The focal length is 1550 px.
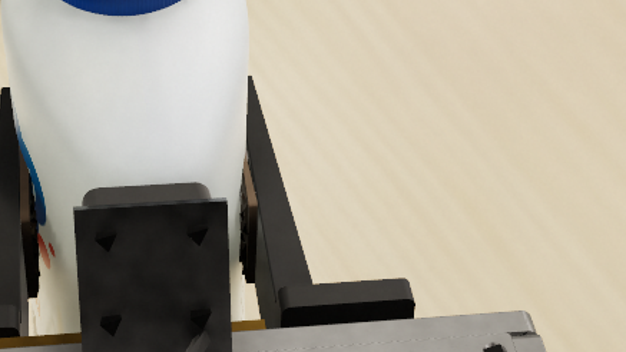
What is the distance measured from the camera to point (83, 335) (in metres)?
0.276

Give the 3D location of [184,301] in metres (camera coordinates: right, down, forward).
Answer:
(-0.023, 0.023, 0.278)

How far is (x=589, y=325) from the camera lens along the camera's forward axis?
591 mm

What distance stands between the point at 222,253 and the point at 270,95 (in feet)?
1.274

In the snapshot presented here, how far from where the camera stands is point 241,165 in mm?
342

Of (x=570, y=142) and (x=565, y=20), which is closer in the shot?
(x=570, y=142)

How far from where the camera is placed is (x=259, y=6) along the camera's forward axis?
697 mm

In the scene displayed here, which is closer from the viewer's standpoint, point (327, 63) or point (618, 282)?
point (618, 282)

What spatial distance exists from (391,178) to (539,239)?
0.214 feet

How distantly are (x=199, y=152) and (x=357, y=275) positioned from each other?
0.964 feet

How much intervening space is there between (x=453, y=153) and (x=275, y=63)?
0.089 m

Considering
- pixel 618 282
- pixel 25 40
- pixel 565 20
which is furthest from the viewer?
pixel 565 20

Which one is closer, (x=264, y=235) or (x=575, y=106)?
(x=264, y=235)

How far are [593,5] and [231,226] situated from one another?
41.0 centimetres

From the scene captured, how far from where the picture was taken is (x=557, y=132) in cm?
65.7

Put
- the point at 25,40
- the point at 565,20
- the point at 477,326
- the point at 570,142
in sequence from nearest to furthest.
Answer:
the point at 477,326, the point at 25,40, the point at 570,142, the point at 565,20

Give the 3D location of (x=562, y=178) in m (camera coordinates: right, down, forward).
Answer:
(0.103, 0.001, 0.640)

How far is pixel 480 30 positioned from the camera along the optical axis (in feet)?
2.283

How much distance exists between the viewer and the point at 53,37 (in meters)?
0.317

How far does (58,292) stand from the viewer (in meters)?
0.352

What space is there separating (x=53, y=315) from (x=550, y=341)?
269mm

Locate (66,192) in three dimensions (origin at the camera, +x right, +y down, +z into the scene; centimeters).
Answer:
(-5.1, 0.3, 32.1)

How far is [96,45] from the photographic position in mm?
314
